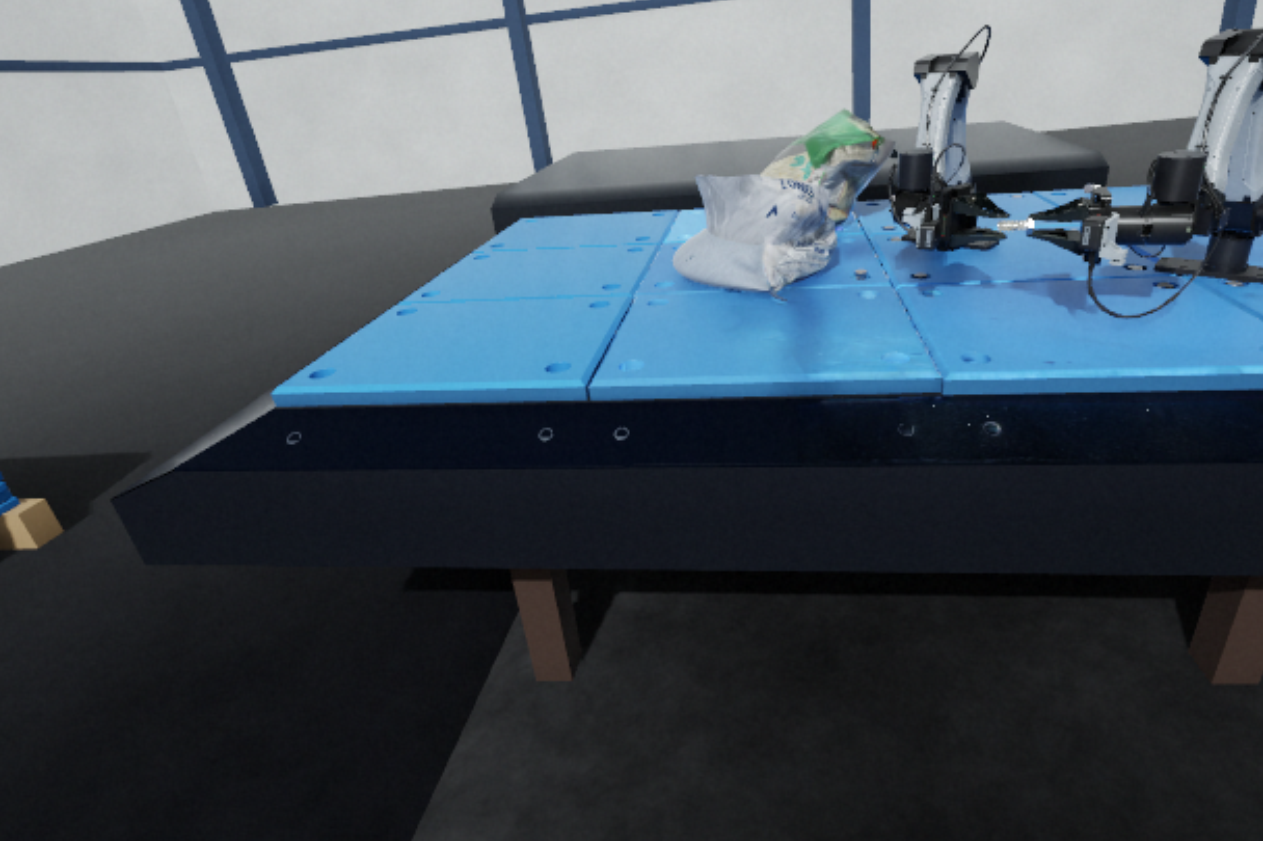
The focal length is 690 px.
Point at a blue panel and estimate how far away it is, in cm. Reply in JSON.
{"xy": [1047, 318], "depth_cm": 109.5}
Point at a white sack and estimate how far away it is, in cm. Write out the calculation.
Position in the image: (788, 231)
Opposite edges: (706, 223), (834, 249)
Size in pixels = sqrt((834 - 706)^2 + (249 - 223)^2) = 131 px
True size: about 26.0 cm
Depth = focal length * true size / size in pixels = 690 * 26.0 / 131 = 136.9 cm
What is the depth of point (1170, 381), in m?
0.912
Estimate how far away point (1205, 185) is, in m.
0.963
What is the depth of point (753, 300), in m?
1.279
